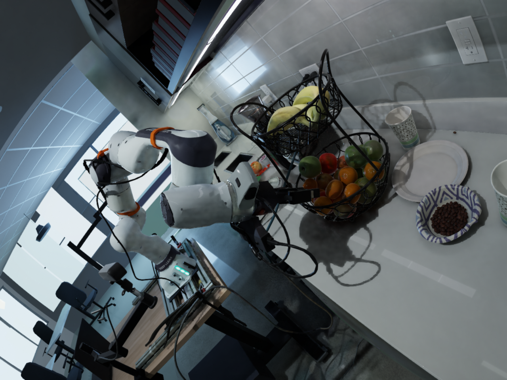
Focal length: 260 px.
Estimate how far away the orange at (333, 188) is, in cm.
68.9
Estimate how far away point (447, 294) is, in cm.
35.2
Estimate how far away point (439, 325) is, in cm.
32.6
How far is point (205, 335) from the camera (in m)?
1.996
